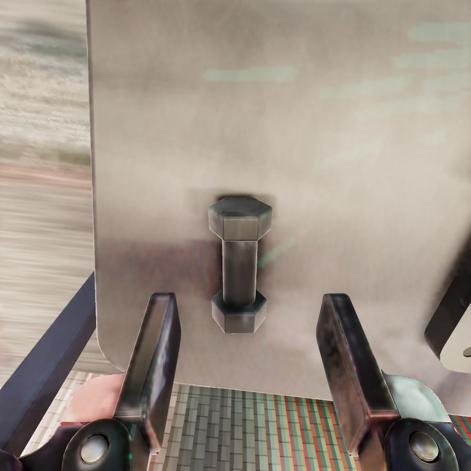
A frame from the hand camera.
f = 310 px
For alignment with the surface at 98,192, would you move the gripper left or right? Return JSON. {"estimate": "left"}
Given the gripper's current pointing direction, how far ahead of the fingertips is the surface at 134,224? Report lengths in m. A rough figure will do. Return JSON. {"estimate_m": 0.03}
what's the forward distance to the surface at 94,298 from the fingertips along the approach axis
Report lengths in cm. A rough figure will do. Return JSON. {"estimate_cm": 25}
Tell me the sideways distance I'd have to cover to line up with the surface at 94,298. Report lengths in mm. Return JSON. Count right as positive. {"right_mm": -213}
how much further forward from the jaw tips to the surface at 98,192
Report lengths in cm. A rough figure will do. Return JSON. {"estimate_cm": 3}
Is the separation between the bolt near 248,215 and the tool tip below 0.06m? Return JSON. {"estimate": true}
